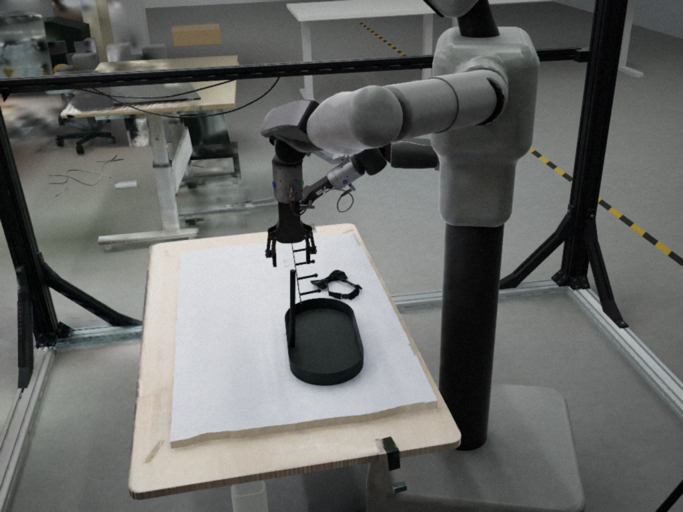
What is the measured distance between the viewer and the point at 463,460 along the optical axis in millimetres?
1779

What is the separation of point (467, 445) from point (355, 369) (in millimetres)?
520

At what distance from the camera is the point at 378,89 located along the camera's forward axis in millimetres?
1007

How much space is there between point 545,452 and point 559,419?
144 mm

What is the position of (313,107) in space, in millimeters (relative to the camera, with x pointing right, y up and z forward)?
(-46, 244, 1170)

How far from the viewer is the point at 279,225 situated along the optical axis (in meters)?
1.411

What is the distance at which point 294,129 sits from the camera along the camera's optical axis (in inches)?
46.32

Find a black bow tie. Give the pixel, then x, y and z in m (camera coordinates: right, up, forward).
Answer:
(333,277), at (-0.021, -0.055, 1.812)

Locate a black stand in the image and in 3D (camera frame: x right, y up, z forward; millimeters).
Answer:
(333, 329), at (-17, -166, 1612)

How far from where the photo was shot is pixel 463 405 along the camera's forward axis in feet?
5.724

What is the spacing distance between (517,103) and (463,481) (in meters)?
0.911

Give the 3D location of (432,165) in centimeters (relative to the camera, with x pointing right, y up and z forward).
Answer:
(22.9, 22.9, 180.0)

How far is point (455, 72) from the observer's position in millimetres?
1318

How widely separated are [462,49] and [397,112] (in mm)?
382

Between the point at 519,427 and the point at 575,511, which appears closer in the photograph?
the point at 575,511

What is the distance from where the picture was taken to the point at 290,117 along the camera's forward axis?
1.188 metres

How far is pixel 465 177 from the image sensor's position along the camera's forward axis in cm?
145.4

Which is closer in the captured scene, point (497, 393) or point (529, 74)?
point (529, 74)

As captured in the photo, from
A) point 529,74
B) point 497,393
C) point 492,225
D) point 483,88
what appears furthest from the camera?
point 497,393
